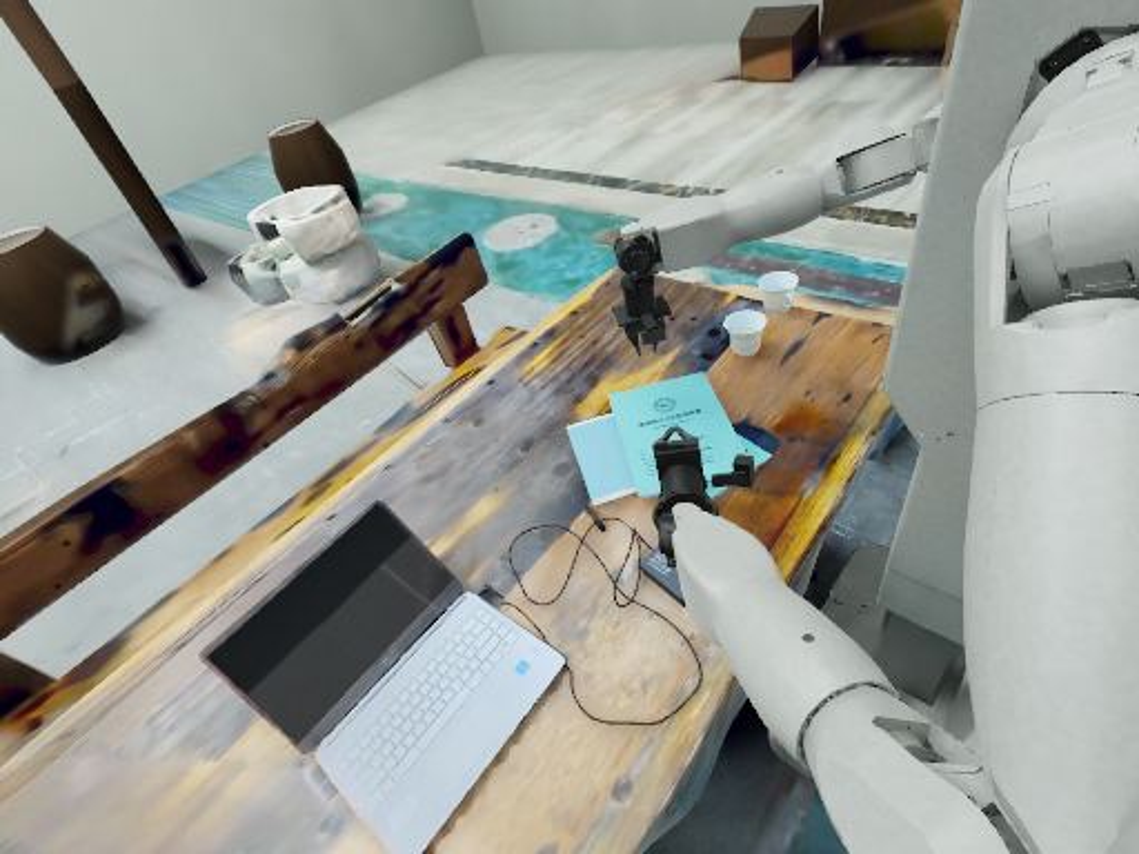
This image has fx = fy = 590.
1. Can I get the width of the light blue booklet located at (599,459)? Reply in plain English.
Somewhere near 3.6 inches.
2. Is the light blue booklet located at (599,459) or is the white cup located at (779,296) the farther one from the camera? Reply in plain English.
The white cup is further.
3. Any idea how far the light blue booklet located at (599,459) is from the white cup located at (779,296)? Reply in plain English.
23.2 inches or so.
